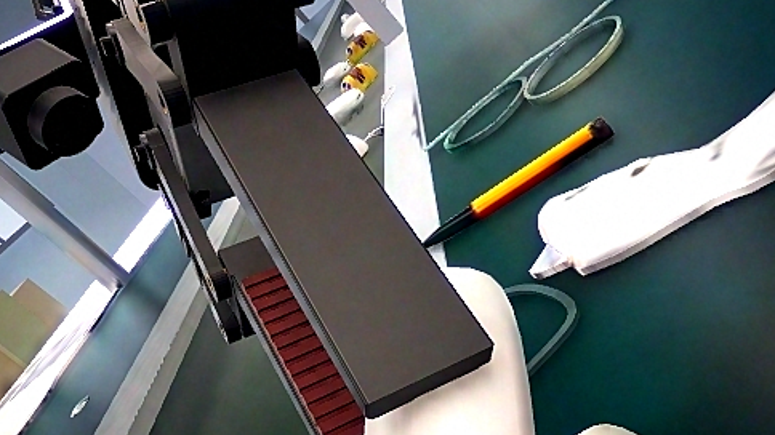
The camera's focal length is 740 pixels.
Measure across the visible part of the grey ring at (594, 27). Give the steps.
Real size ~ 7.9 cm
Opposite edges: (526, 99), (622, 22)
Size in pixels = sqrt((622 - 526)**2 + (99 - 22)**2) = 123 px
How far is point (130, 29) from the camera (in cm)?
17.6
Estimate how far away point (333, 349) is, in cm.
11.4
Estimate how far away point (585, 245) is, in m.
0.322
